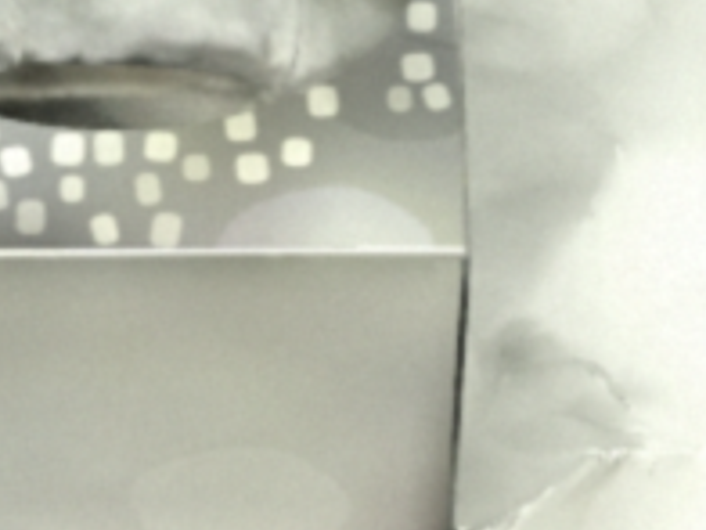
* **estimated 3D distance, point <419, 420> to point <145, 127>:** 63 mm.
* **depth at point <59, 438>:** 859 mm.
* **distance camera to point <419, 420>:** 856 mm.
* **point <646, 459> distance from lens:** 882 mm.
